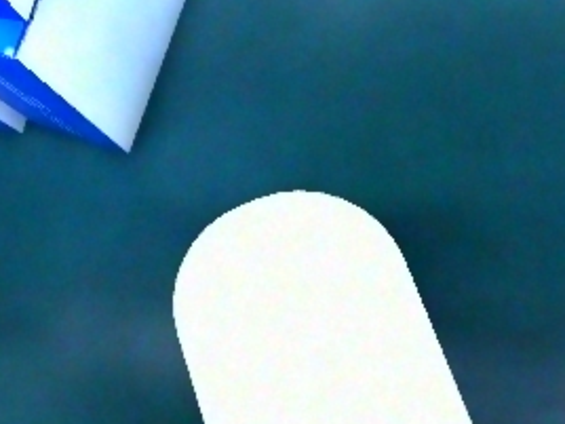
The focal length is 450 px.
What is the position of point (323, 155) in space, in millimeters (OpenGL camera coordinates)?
(16, 27, -262)

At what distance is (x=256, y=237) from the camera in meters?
0.16

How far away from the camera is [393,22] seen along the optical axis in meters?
0.28

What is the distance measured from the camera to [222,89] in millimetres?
277

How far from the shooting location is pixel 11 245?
0.27 m

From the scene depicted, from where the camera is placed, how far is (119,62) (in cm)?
23.9

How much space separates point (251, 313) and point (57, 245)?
174 millimetres

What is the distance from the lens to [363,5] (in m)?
0.28

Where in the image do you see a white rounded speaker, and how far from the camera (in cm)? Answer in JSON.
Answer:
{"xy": [281, 319], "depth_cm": 15.2}

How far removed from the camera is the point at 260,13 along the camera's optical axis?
28.6 cm

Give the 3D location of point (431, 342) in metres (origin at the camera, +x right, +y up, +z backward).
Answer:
(0.041, -0.041, -0.147)

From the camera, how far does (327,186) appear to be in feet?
0.85

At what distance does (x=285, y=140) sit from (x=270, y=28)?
0.07m

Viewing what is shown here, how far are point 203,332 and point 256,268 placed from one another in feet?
0.09

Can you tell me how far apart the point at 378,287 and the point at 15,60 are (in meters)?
0.16
